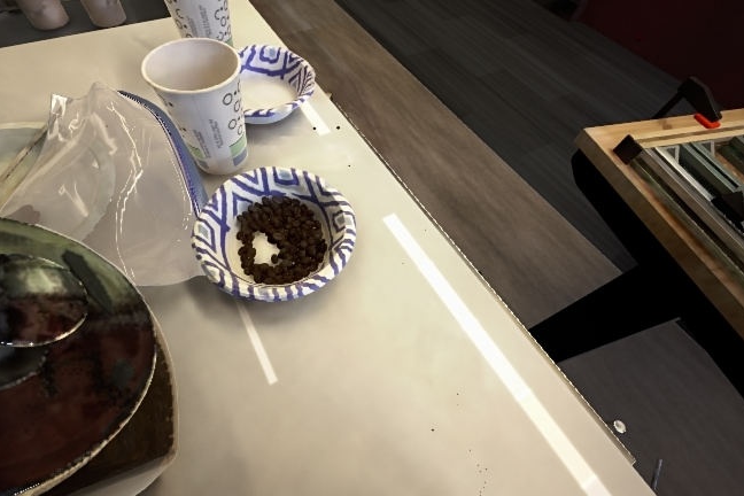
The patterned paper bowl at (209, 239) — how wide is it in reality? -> about 14.9 cm
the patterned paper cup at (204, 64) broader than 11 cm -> no
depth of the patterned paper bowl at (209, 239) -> about 31.2 cm
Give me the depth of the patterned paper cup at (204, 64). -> about 34.7 cm
